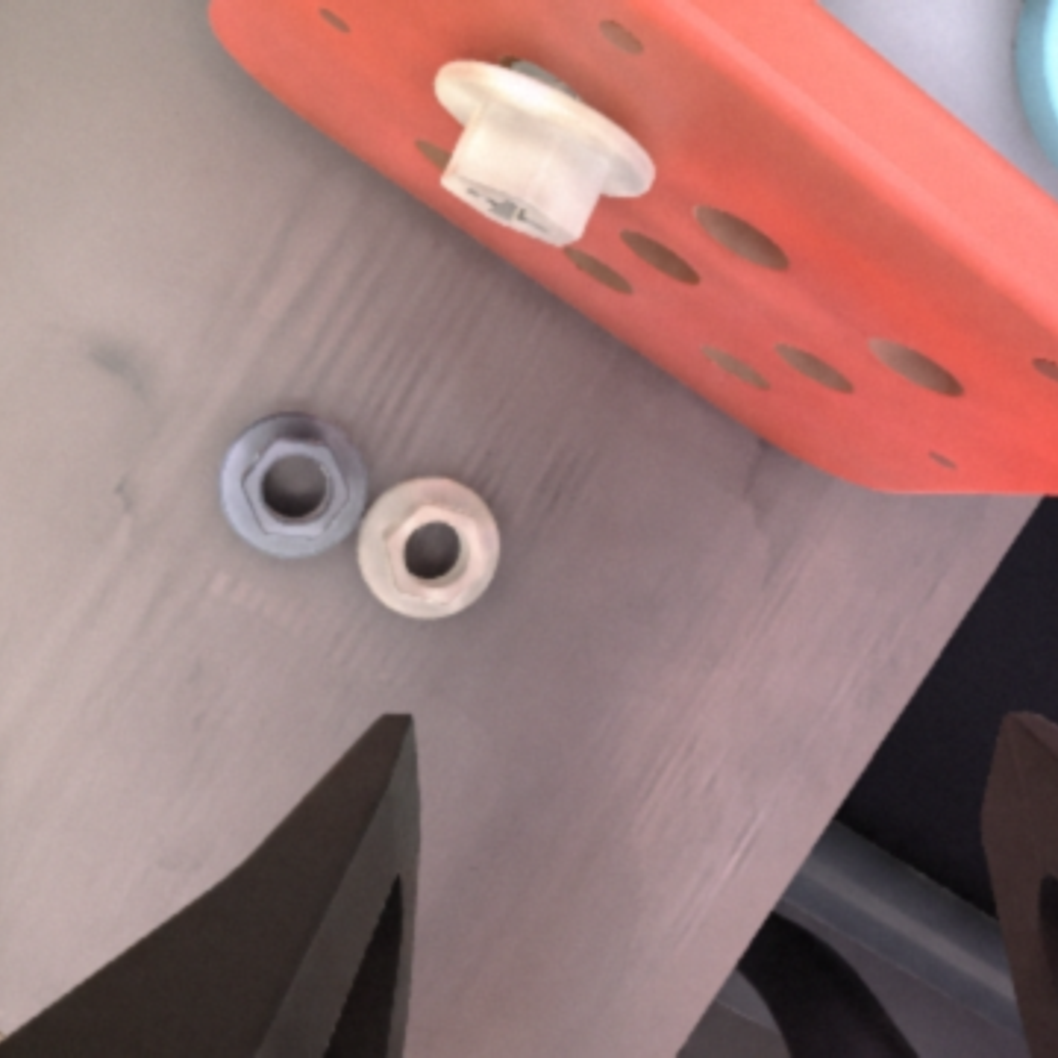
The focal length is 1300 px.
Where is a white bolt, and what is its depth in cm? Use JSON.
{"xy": [530, 148], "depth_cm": 17.1}
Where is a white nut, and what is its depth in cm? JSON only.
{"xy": [477, 559], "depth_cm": 29.0}
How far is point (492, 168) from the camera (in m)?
0.172
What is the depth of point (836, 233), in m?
0.166
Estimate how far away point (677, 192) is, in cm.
18.6
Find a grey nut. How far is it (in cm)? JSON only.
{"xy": [257, 512], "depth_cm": 27.7}
